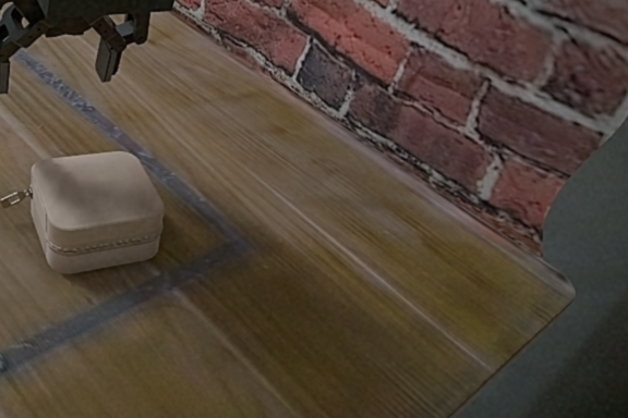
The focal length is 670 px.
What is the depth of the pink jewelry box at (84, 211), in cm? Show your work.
Actual size ≈ 11.0 cm
Edge pixels: (34, 220), (160, 198)
Size in the image = √((160 − 34)² + (220 − 198)²) = 128 px
Distance = focal length × actual size / size in the image = 670 × 11.0 / 128 = 57.6 cm
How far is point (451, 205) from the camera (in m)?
0.741
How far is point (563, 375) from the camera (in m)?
1.352
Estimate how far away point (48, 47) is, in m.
0.855
